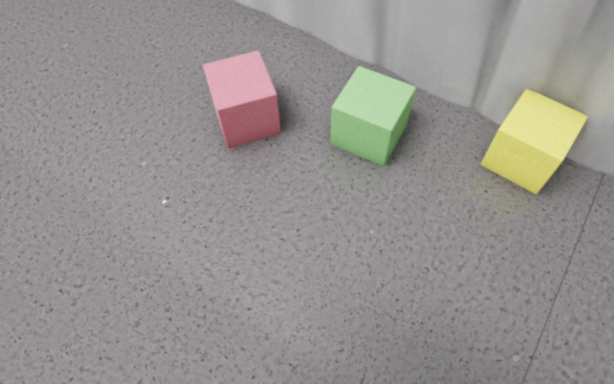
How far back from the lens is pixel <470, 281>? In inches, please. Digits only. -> 14.7
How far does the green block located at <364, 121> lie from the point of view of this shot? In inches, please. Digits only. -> 15.4
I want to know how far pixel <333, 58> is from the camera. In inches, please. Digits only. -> 19.6
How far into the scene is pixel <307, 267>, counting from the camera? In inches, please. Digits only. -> 15.0
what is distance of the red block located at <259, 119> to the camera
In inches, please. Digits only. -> 16.6
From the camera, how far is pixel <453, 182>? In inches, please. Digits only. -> 16.5
